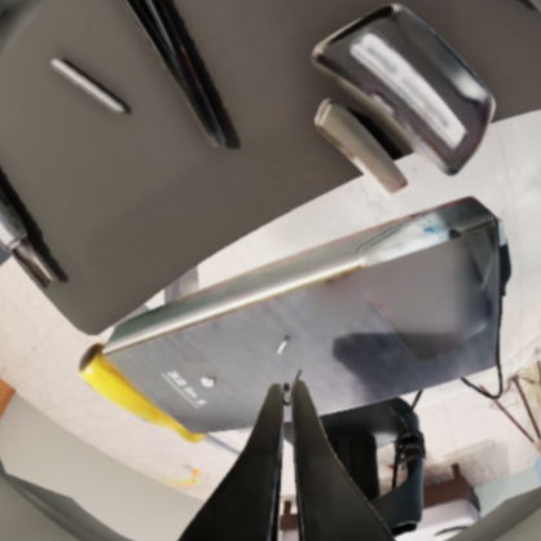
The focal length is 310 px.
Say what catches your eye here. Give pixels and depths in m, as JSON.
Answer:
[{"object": "grey case sleeve", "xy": [430, 263], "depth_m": 0.108}, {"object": "black tweezers", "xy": [202, 106], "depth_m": 0.101}]

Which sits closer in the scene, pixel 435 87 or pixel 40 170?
pixel 435 87

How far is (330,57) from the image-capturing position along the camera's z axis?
6.9 centimetres

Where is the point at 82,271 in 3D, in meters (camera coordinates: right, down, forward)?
(-0.110, -0.003, 0.160)

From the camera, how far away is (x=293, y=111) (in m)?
0.108

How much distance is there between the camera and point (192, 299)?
152 mm

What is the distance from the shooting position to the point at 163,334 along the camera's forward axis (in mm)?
143

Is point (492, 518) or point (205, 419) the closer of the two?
point (492, 518)

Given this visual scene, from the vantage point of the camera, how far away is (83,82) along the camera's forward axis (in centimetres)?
10.0

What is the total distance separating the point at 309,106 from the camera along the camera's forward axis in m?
0.107

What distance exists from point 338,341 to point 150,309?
0.350 ft

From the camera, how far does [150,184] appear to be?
13.0cm

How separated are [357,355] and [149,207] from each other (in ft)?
0.392

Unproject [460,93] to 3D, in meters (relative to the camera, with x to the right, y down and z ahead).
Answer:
(0.053, -0.053, 0.068)

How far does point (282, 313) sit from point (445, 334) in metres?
0.077

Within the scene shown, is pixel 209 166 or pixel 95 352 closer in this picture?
pixel 209 166

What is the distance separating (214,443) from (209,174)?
21.2 centimetres

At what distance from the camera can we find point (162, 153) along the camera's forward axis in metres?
0.121
